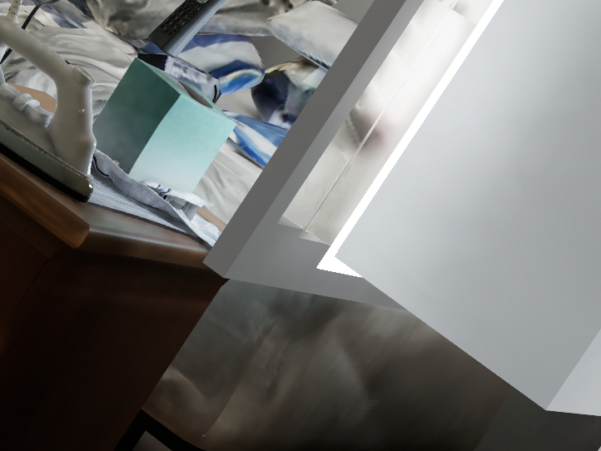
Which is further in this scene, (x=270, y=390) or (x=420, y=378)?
(x=420, y=378)

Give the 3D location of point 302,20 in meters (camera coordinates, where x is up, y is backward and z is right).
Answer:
(0.320, -5.372, 0.003)

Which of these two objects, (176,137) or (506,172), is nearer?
(506,172)

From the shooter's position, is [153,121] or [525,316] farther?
[153,121]

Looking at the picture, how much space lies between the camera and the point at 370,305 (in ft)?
16.467

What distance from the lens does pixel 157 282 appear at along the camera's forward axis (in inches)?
171.73

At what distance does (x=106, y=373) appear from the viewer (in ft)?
14.453

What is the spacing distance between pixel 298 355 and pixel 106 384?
1.731 ft

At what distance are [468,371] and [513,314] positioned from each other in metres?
1.617

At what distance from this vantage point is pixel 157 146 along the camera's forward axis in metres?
4.323

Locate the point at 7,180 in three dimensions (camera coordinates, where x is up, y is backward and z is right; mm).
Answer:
(52, -4007, -342)

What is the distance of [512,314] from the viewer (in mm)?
4013

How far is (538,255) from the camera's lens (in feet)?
13.149

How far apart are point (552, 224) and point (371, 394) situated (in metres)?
1.297

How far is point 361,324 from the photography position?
5043mm

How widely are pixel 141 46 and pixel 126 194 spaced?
1238mm

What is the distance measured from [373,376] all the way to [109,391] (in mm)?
826

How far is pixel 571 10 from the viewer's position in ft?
13.182

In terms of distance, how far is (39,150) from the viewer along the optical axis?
4.051m

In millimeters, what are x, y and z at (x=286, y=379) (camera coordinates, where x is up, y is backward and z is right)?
(-219, -4907, -20)

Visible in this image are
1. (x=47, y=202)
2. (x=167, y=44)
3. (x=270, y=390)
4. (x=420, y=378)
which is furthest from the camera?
(x=420, y=378)

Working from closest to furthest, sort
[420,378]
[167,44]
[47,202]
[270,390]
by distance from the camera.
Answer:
[47,202] < [167,44] < [270,390] < [420,378]

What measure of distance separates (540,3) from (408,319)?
1.224 meters
